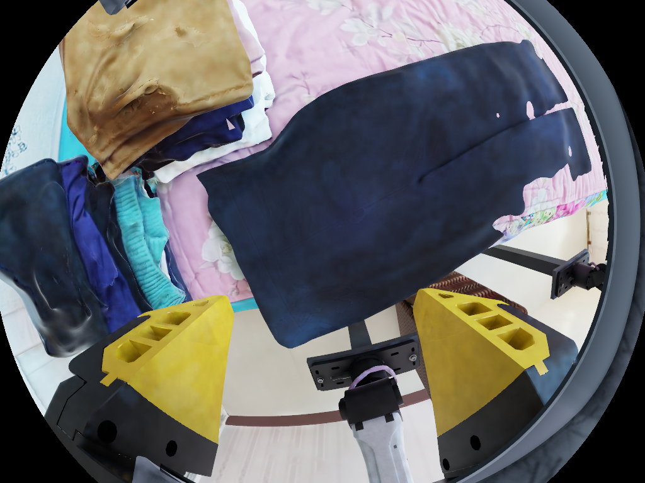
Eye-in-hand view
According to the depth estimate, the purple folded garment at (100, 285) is 181 millimeters from the camera.
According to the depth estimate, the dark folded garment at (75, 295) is 138 millimeters from the camera.
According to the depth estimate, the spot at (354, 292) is 380 millimeters from the camera.
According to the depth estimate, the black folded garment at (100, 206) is 189 millimeters from the camera.
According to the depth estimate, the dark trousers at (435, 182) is 325 millimeters from the camera.
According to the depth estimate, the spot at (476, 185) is 326 millimeters from the camera.
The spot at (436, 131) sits 318 millimeters from the camera.
